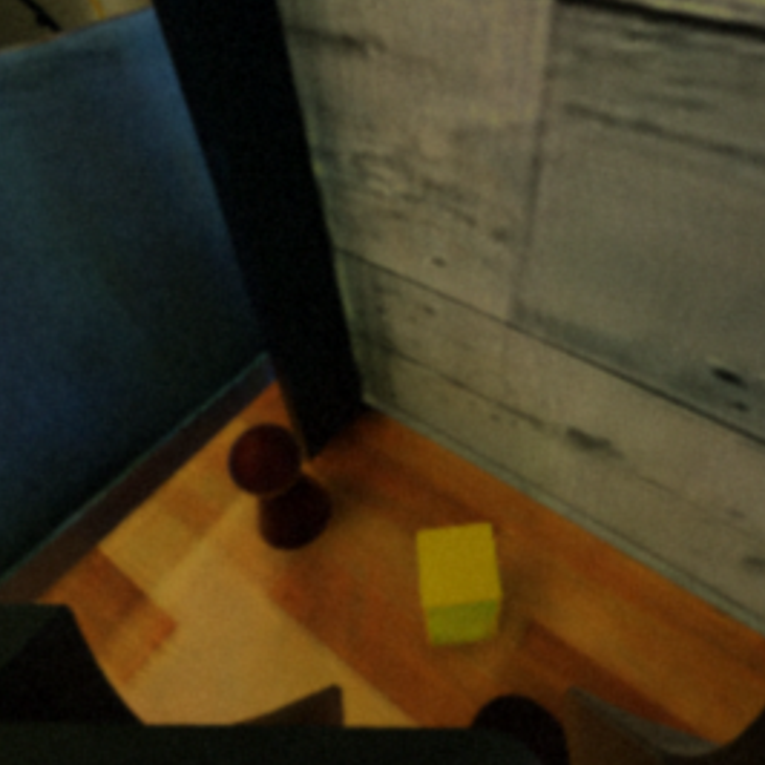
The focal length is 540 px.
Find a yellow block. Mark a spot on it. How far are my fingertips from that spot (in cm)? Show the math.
Where the fingertips would meet: pixel (453, 701), depth ≈ 13.8 cm
Yellow block: pixel (455, 585), depth ≈ 19.7 cm
Ahead = object depth − fingertip depth = 19.7 − 13.8 = 5.9 cm
Right of the fingertips ≈ 0.1 cm
Down from the fingertips ≈ -0.1 cm
Distance = √(ahead² + right² + down²) = √(5.9² + 0.1² + (-0.1)²) = 5.9 cm
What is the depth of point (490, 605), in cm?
19.9
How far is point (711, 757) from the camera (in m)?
0.064
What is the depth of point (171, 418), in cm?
36.4
